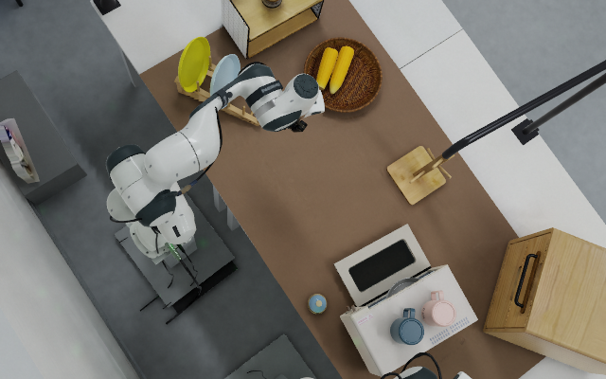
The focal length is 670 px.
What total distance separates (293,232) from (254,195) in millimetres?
183

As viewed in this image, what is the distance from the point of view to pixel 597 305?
6.587 feet

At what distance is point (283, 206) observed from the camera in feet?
7.489

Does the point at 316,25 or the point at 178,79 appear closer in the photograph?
the point at 178,79

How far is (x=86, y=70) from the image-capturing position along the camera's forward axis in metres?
3.075

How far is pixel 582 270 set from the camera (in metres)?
2.025

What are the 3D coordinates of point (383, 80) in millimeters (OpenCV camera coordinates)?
(290, -397, 2415)

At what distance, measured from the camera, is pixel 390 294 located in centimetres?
215.0

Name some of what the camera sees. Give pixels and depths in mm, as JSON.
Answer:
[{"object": "blue mug", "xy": [414, 335], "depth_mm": 1961}, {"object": "dark gray box", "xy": [44, 155], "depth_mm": 2763}, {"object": "wooden mug stand", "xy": [412, 169], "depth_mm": 2354}]

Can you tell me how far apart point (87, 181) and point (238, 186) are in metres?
1.016

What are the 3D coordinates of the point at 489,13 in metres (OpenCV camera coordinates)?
(0.944, -0.891, 3.376)

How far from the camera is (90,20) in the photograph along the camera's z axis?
3.128 meters

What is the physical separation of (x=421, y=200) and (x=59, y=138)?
152.4cm

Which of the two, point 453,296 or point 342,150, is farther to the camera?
point 342,150

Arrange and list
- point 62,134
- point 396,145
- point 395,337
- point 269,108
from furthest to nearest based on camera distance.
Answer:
point 62,134
point 396,145
point 395,337
point 269,108

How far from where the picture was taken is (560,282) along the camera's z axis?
2.007m

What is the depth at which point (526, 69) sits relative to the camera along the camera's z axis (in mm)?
3334

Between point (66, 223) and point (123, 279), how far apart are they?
356 millimetres
